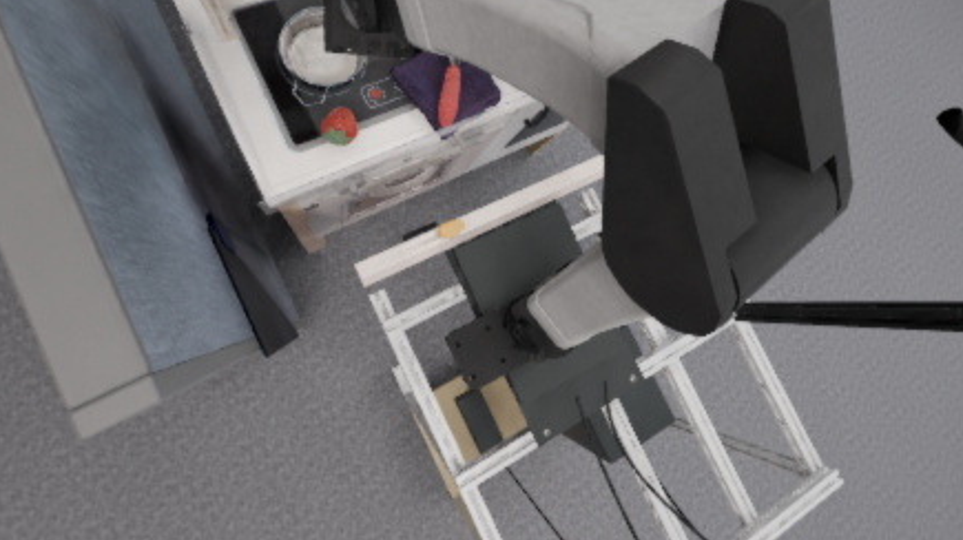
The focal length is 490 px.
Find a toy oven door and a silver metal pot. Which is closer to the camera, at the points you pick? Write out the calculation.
Toy oven door: pixel (375, 189), depth: about 73.9 cm
Silver metal pot: pixel (308, 56), depth: about 59.3 cm
Compare the depths: 59.3 < 73.9
Closer to the camera: silver metal pot
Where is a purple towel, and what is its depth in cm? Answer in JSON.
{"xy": [421, 69], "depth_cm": 61.1}
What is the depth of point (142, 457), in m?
1.04
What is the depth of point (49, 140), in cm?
28.3
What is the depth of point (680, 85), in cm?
15.9
